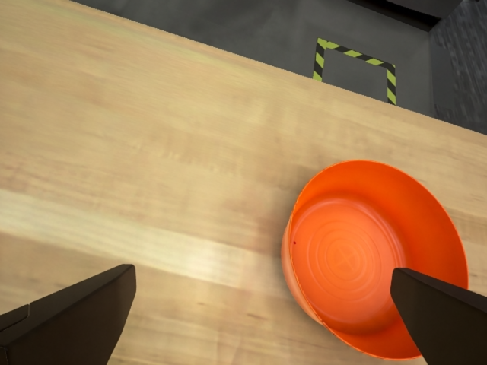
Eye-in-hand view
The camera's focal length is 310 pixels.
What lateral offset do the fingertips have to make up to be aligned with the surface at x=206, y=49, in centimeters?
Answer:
left by 3.8 cm
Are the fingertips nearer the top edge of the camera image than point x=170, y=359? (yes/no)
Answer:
yes
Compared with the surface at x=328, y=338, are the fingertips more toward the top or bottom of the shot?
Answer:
top
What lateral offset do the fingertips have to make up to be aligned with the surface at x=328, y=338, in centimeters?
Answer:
right by 5.0 cm
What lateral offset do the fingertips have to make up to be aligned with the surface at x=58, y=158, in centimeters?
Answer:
left by 13.3 cm
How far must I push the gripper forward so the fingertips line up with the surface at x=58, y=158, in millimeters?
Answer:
118 mm
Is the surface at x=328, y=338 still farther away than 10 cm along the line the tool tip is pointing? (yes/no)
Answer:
no
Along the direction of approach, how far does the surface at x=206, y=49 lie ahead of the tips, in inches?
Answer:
7.9 in
